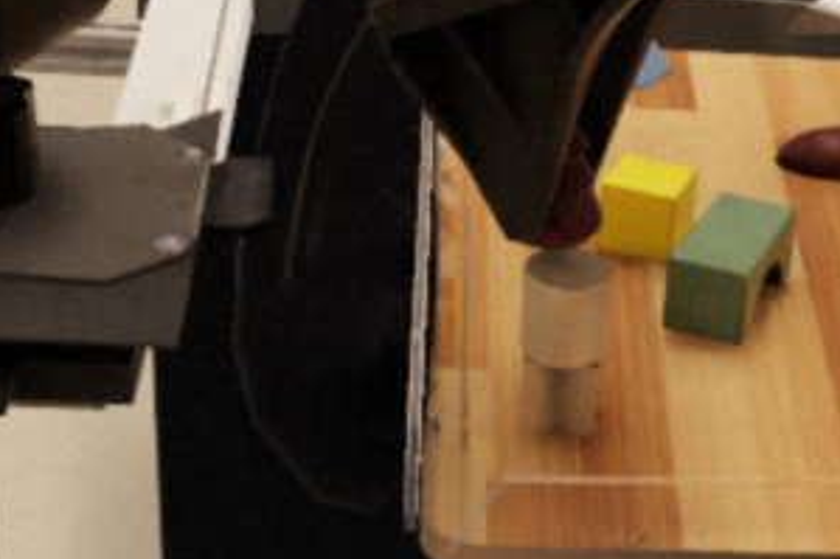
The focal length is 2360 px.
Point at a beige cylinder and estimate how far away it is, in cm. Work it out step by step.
Pixel: (580, 290)
Edges: (523, 305), (609, 310)
Span in pixels = √((609 - 523)² + (310 - 305)²) = 86 px
True span ≈ 2.7 cm
Depth = focal length · true span / span in pixels = 2360 · 2.7 / 86 = 74.1 cm
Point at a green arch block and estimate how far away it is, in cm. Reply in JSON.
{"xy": [720, 285], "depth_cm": 82.7}
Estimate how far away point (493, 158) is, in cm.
72.0
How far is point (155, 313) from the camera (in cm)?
77.2
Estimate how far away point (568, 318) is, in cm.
75.0
